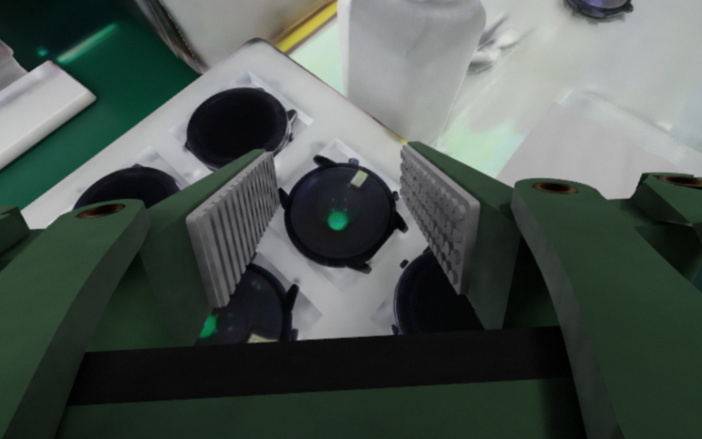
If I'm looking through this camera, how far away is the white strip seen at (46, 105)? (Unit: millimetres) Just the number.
214
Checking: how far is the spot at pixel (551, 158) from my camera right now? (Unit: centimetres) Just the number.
19.9
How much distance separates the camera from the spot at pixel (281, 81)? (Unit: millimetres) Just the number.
161
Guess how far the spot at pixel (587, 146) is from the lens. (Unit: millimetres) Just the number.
202
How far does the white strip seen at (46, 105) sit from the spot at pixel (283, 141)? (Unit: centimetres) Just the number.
20.1
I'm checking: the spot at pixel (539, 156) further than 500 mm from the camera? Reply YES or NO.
NO
